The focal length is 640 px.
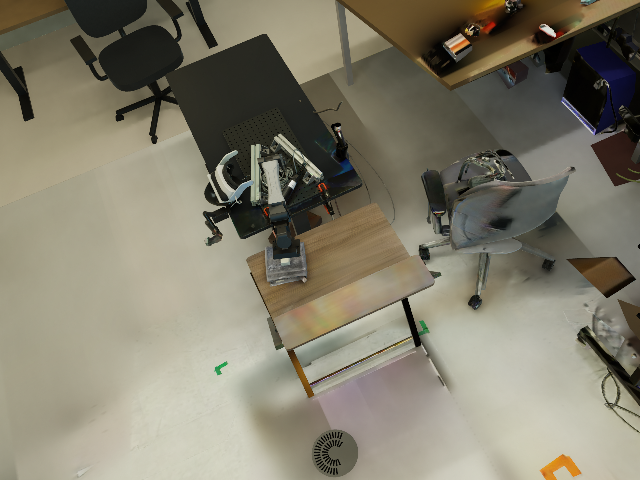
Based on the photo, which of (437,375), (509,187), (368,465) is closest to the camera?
(509,187)

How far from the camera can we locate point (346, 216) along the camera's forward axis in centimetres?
282.6

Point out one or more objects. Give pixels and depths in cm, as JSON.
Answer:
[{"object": "headset", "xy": [224, 173], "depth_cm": 282.4}]

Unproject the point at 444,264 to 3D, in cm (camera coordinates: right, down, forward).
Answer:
(66.8, 13.3, 343.6)

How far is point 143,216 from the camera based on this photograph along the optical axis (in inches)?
153.53

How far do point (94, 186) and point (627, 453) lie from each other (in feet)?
10.918

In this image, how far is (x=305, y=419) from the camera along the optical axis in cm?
307.7

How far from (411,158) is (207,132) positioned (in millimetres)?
1306

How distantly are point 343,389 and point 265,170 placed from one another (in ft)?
4.027

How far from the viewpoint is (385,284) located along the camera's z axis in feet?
8.100

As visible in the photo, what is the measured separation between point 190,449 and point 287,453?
1.558 feet

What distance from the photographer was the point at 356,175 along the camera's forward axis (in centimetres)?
288.9

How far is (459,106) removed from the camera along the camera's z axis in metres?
4.040

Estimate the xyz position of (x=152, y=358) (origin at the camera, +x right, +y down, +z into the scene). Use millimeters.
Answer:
(-883, 625, 3364)

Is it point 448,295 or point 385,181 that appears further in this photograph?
point 385,181

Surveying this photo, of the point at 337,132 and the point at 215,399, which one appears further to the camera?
the point at 215,399

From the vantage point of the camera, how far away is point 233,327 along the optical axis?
3.401m

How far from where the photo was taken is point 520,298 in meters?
3.270
